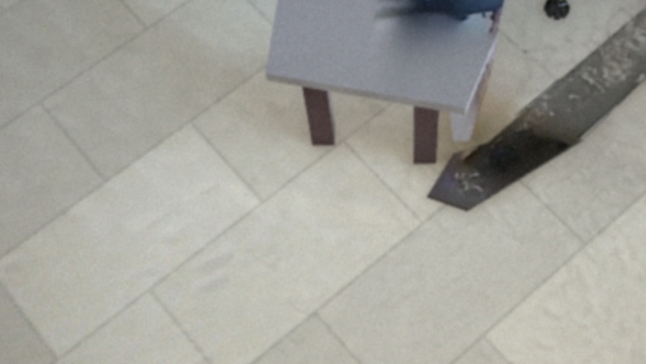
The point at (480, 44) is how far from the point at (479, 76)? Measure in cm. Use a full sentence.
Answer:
As the crow flies, the point at (479, 76) to the point at (480, 44) is 4.0 cm.
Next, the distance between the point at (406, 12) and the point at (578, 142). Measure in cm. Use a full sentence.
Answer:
distance from the point at (406, 12) to the point at (578, 142) is roughly 31.2 cm
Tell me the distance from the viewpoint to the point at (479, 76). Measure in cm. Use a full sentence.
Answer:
Seen from the camera, the point at (479, 76) lies at a depth of 109.4 cm.
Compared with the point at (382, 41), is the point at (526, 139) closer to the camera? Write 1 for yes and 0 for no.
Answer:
0
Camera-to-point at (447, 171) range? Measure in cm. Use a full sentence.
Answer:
From where the picture was taken, the point at (447, 171) is about 128.7 cm away.
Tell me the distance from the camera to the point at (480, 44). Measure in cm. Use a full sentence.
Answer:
Along the camera's viewing axis, the point at (480, 44) is 111.1 cm out.
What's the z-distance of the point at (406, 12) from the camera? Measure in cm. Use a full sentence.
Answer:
Along the camera's viewing axis, the point at (406, 12) is 113.6 cm out.
